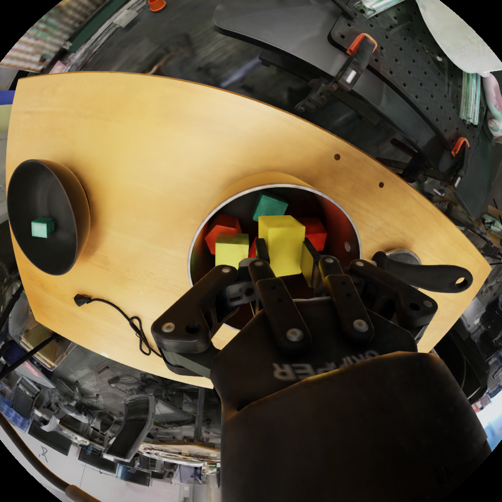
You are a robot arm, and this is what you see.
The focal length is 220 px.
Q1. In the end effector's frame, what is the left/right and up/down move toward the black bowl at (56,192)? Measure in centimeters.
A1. 31.9 cm left and 5.2 cm up

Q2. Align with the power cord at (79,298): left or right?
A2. left

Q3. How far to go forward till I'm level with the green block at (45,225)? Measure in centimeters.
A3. roughly 7.5 cm

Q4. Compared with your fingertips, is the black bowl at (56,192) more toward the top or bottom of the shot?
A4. top

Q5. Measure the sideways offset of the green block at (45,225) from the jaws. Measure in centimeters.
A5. 33.3 cm left

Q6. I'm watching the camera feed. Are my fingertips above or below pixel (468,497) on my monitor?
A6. above

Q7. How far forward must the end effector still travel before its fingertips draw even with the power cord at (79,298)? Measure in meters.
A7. roughly 0.101 m

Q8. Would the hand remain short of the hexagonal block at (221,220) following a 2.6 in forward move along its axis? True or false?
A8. true

